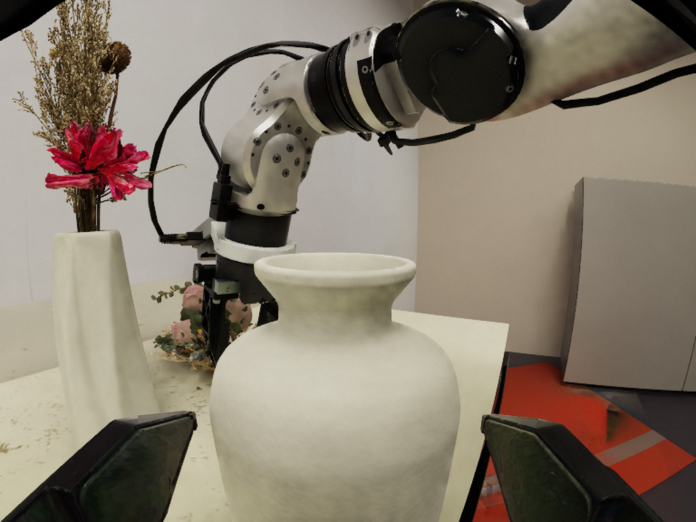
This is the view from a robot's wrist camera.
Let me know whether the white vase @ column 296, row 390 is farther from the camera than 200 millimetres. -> No.
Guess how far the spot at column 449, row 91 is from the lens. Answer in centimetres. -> Roughly 15.0 centimetres.
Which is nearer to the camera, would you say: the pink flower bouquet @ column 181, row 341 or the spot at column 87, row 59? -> The spot at column 87, row 59.
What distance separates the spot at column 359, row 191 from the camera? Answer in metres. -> Roughly 1.797 metres.
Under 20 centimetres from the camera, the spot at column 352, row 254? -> Yes.
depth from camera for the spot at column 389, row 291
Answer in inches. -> Roughly 3.4 inches.
